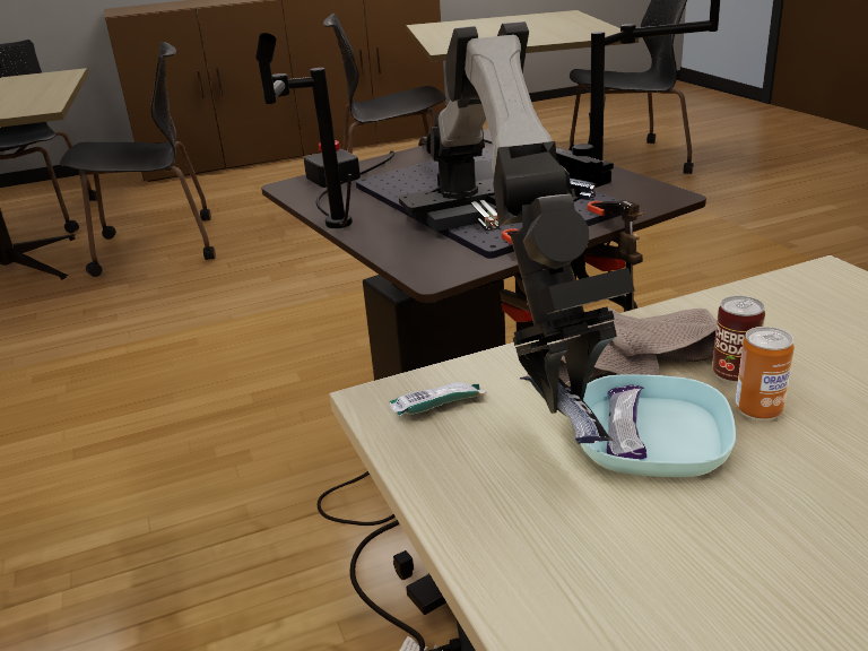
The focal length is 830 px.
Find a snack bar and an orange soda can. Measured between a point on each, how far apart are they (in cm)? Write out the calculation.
Snack bar: pixel (581, 424), depth ≈ 90.0 cm
Orange soda can: pixel (770, 357), depth ≈ 97.3 cm
Gap across the image ≈ 24.5 cm
Depth gap = 97.3 − 90.0 = 7.3 cm
Distance = √(gap across the image² + depth gap²) = √(24.5² + 7.3²) = 25.6 cm
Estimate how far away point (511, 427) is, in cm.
104.0
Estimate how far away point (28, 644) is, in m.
1.700
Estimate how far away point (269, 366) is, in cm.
265.8
